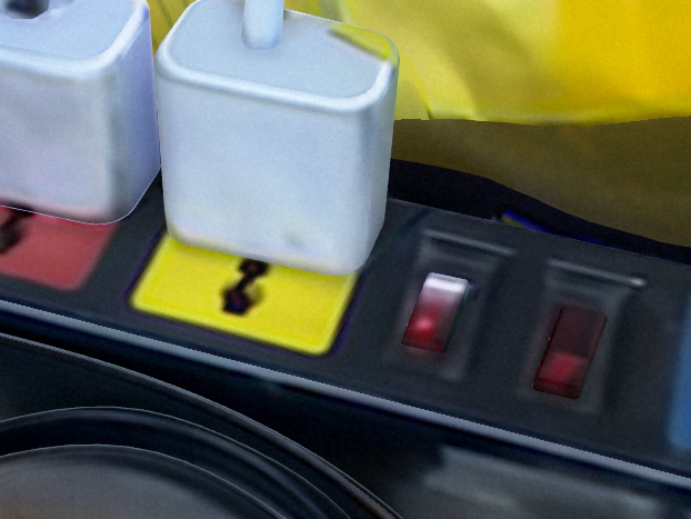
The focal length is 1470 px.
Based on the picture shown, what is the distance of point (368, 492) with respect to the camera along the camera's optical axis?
9.80 inches

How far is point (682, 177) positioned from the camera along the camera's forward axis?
26.6cm

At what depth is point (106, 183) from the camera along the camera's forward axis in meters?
0.279

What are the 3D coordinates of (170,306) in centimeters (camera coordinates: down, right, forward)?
(0.9, -3.2, 27.3)

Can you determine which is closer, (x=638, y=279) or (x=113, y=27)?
(x=113, y=27)

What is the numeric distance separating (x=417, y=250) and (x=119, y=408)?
66 millimetres

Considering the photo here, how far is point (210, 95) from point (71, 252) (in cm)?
4.7

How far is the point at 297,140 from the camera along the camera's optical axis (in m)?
0.259

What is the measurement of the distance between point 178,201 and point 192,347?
0.029 m

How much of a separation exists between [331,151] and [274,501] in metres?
0.062

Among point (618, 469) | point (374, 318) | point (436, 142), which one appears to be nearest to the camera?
point (618, 469)

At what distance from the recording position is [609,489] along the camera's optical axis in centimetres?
25.5

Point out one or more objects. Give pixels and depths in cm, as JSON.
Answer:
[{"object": "white charger", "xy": [24, 122], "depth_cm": 27.0}]

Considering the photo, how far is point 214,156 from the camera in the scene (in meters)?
0.267

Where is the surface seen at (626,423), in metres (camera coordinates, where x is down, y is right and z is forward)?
(0.029, 0.049, 0.259)

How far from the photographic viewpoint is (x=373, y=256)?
285 millimetres

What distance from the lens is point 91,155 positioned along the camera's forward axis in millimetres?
272

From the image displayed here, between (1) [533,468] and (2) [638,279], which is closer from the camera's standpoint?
(1) [533,468]
